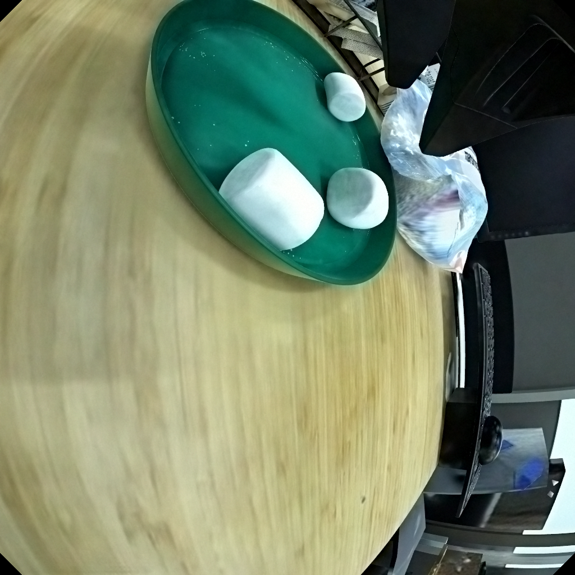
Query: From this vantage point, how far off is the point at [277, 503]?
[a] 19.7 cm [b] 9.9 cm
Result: b
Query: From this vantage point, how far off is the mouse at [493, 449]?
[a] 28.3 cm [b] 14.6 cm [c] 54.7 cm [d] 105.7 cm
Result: a
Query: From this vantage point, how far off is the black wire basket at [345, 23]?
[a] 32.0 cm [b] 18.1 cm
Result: b
